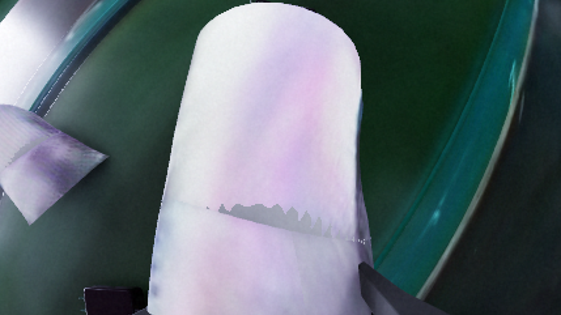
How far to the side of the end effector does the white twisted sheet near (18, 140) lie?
27.8 cm to the left

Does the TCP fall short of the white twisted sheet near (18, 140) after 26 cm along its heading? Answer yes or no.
No

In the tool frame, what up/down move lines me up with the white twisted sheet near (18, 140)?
3.6 cm up

